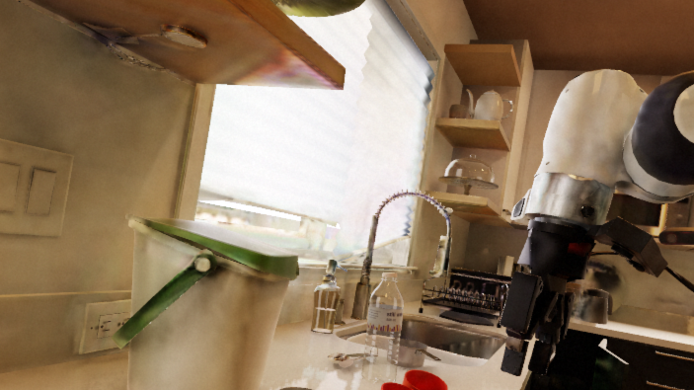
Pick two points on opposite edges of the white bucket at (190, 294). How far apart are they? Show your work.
True size ≈ 18.3 cm
Edge pixels: (130, 314), (274, 331)
Apparent size = √((274 − 130)² + (331 − 314)²) = 145 px
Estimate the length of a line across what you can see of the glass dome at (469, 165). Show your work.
True size ≈ 20.7 cm
Edge pixels: (450, 163), (492, 169)
Apparent size = √((492 − 450)² + (169 − 163)²) = 42 px
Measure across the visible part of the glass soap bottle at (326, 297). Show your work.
True size ≈ 18.9 cm
Edge pixels: (318, 333), (335, 260)
Apparent size = √((335 − 318)² + (333 − 260)²) = 75 px
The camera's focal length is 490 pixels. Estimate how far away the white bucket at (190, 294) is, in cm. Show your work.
Depth = focal length × true size ÷ apparent size = 490 × 18.3 ÷ 145 = 61.8 cm
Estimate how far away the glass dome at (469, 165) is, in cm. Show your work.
Depth = focal length × true size ÷ apparent size = 490 × 20.7 ÷ 42 = 241.5 cm
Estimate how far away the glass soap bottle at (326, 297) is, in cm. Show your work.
Depth = focal length × true size ÷ apparent size = 490 × 18.9 ÷ 75 = 123.5 cm
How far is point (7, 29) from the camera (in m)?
0.620
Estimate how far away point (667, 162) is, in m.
0.434
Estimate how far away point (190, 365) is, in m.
0.582
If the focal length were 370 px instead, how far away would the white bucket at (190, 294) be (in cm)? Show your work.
Depth = focal length × true size ÷ apparent size = 370 × 18.3 ÷ 145 = 46.7 cm
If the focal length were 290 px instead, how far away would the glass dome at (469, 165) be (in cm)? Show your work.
Depth = focal length × true size ÷ apparent size = 290 × 20.7 ÷ 42 = 142.9 cm
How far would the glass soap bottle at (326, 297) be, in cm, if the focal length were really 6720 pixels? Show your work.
Depth = focal length × true size ÷ apparent size = 6720 × 18.9 ÷ 75 = 1693.4 cm
